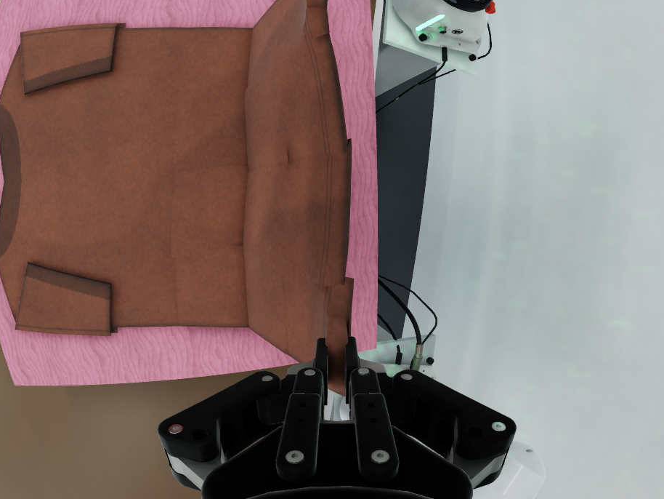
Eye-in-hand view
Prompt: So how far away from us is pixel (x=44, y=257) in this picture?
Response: The camera is 25.0 cm from pixel (x=44, y=257).

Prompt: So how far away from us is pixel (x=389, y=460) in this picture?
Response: The camera is 8.6 cm from pixel (x=389, y=460).

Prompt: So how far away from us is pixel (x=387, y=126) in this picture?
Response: The camera is 124.8 cm from pixel (x=387, y=126).

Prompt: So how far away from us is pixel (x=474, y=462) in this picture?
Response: The camera is 9.4 cm from pixel (x=474, y=462).

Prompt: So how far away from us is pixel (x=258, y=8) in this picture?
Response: The camera is 28.9 cm from pixel (x=258, y=8).

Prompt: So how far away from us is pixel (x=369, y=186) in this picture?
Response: The camera is 36.1 cm from pixel (x=369, y=186).

